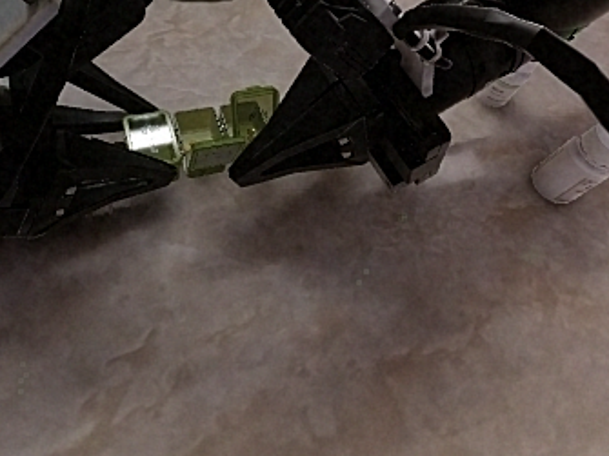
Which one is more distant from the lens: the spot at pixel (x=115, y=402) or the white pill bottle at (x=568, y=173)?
white pill bottle at (x=568, y=173)
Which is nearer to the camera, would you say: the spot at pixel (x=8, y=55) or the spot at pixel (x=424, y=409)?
spot at pixel (x=8, y=55)
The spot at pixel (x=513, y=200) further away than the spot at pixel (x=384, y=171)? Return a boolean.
true
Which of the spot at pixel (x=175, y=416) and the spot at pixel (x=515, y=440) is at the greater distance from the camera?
spot at pixel (x=515, y=440)
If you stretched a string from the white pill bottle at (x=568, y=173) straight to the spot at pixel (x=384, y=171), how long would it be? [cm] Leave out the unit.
14.8
